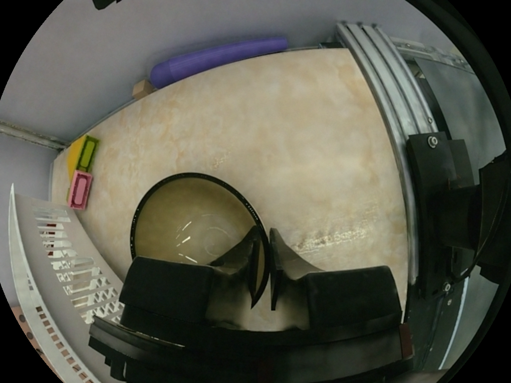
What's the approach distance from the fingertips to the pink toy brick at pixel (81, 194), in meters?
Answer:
around 0.060 m
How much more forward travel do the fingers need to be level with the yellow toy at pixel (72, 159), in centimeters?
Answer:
around 11.0 cm
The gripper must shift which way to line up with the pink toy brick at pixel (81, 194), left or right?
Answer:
left
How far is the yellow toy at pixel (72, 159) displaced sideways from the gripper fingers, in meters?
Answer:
left: 0.361 m
